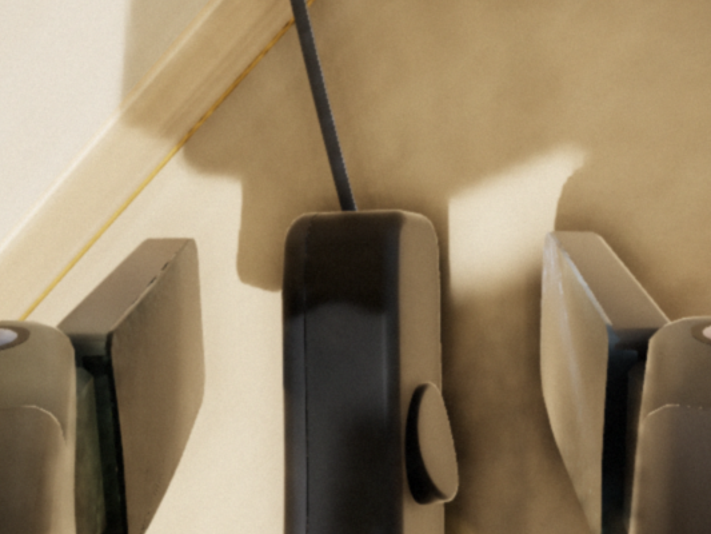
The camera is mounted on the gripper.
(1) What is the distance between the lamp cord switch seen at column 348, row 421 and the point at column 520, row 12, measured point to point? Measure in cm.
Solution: 5.9
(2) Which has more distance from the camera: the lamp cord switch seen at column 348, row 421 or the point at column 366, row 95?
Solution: point at column 366, row 95
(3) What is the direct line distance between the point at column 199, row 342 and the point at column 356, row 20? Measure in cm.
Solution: 5.2
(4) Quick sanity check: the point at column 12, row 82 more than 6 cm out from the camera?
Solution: yes
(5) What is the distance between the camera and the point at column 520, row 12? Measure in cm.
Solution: 12.6
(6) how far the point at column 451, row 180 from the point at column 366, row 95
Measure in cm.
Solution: 1.8
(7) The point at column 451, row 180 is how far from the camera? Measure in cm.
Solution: 12.9
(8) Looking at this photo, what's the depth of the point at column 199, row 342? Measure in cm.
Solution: 11.9
